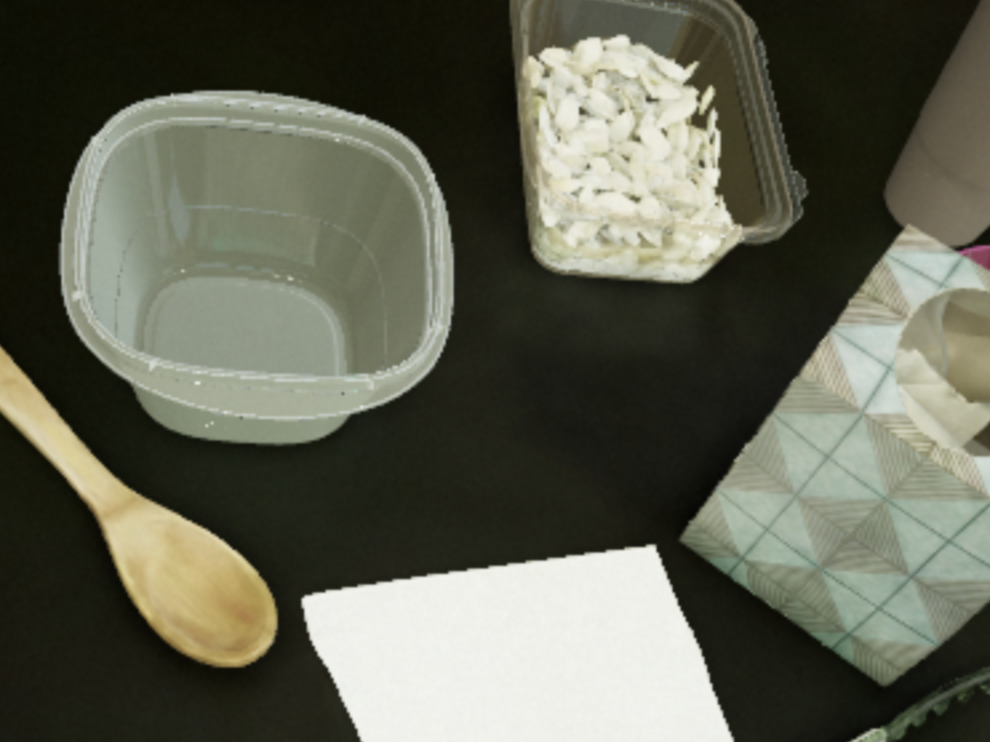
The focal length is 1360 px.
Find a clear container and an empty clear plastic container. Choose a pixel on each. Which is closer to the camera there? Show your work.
Clear container: pixel (607, 6), depth: about 75.2 cm
Empty clear plastic container: pixel (212, 252), depth: about 65.2 cm
Comparison: 65.2 < 75.2
Closer to the camera: empty clear plastic container
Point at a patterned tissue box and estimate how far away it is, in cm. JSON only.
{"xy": [807, 537], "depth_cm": 56.6}
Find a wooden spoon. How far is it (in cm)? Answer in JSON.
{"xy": [190, 561], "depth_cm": 56.2}
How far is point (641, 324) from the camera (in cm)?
69.5
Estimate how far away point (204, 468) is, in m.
0.597
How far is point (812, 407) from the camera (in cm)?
52.5
